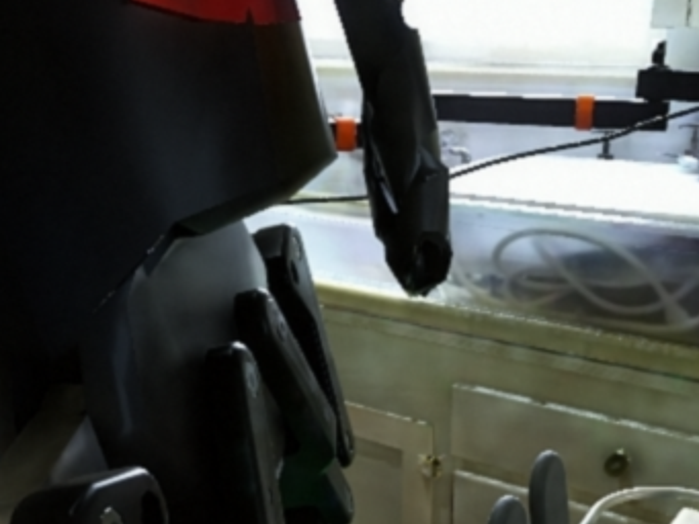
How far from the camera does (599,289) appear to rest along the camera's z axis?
3.564ft

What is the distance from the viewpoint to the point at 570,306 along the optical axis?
1.126 m

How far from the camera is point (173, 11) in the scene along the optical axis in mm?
118

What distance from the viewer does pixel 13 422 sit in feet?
0.385

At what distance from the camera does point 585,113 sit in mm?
807

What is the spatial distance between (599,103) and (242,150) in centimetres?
72.4

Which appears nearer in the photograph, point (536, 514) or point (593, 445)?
point (536, 514)

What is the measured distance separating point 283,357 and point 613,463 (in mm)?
1005

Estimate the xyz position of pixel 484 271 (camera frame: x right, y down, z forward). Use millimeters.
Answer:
(169, 13, 1182)

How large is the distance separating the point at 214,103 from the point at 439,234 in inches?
1.32

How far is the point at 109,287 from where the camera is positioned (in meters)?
0.118

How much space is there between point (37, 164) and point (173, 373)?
34 millimetres

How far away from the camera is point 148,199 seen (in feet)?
0.386

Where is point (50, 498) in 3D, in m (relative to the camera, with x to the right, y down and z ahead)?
(-0.031, 0.024, 0.095)

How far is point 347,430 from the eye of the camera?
223 mm
